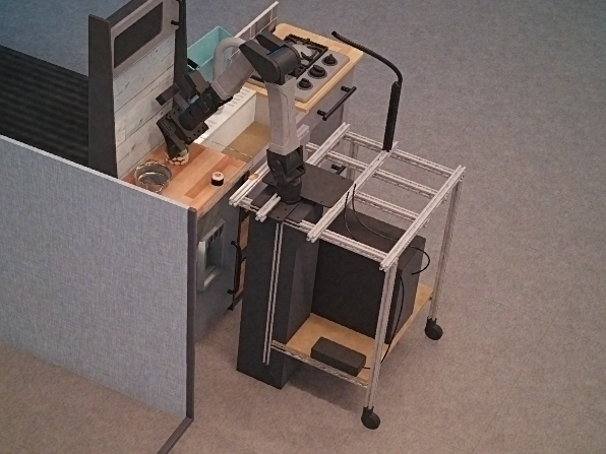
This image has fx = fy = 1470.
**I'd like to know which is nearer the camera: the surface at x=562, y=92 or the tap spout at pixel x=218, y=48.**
The tap spout at pixel x=218, y=48

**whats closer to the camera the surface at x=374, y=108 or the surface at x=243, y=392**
The surface at x=243, y=392

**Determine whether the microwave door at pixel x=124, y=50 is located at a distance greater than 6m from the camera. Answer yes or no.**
No

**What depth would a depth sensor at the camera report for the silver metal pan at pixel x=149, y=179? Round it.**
3.8m

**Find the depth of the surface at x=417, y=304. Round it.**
4.1m

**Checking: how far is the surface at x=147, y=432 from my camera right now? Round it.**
3.8m

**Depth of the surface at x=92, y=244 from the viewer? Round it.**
3.6m

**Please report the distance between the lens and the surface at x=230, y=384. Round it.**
4.0m

